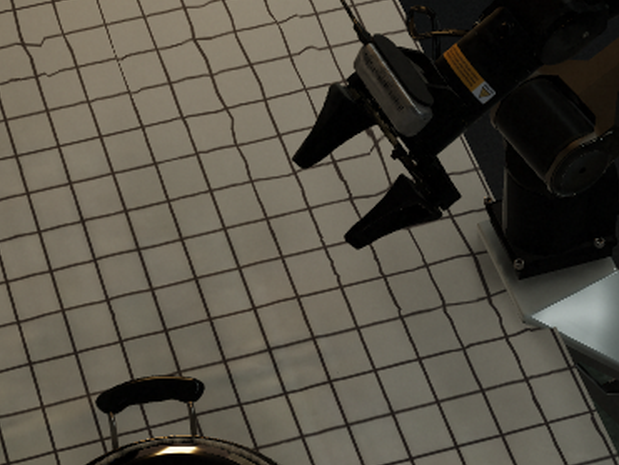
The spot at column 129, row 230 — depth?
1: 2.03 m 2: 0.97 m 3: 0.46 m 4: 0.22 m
1
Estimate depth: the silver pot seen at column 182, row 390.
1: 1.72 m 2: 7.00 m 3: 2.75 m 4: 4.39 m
1
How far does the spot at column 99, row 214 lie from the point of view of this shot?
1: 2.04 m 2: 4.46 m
1
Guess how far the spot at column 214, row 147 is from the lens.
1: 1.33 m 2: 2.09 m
2
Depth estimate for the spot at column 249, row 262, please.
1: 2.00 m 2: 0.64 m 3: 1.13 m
1
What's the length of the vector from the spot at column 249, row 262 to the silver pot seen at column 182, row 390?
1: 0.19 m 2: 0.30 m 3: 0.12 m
2
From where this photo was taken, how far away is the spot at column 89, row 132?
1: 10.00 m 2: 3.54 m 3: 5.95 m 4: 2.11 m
4
